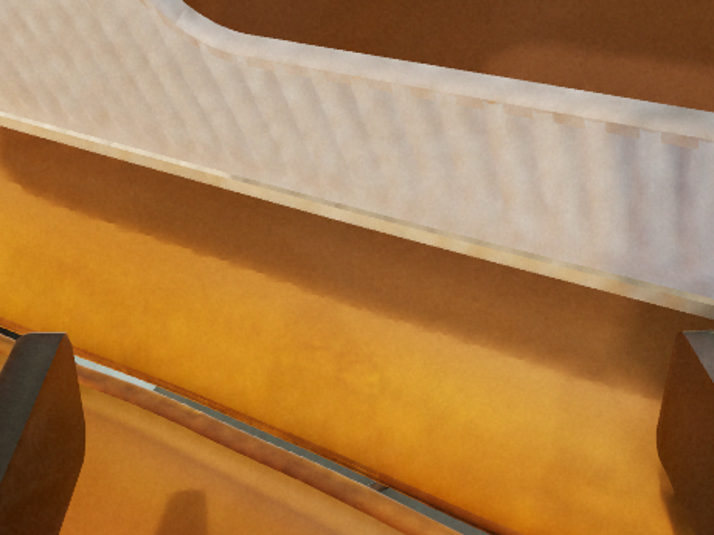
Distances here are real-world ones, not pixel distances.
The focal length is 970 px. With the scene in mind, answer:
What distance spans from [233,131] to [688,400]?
8.0 cm

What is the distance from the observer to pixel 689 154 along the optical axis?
112 millimetres

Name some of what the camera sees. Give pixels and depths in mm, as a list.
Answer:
- white storage box (76,55): 157 mm

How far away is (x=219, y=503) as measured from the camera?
0.587 ft

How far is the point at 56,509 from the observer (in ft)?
0.417

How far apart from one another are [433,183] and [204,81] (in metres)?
0.038

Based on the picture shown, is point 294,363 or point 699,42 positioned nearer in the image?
point 294,363

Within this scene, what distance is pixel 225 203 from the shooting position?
8.31 inches

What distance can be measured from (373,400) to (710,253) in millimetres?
73

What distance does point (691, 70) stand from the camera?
215 millimetres

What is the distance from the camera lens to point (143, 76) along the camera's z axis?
0.153m

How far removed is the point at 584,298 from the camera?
0.179 meters

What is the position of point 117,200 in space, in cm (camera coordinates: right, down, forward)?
(-5.5, -1.5, 21.9)

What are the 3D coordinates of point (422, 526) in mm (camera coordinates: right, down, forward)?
(12, 45, 168)

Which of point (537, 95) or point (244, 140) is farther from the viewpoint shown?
point (244, 140)

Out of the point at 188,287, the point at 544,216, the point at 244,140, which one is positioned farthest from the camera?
the point at 188,287

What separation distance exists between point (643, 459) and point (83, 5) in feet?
0.373

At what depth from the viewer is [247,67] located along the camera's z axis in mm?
135
